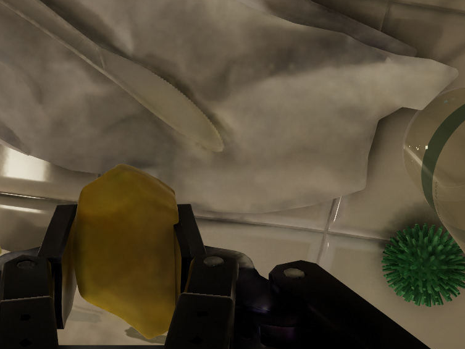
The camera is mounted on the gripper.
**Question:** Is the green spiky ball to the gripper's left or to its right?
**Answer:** I'm going with right.

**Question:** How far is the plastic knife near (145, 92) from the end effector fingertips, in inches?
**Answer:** The plastic knife is 3.6 inches away.

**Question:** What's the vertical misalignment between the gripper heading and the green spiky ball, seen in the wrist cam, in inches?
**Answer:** Offset is 2.2 inches down.

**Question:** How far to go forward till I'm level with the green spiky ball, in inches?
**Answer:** About 2.9 inches, forward only.

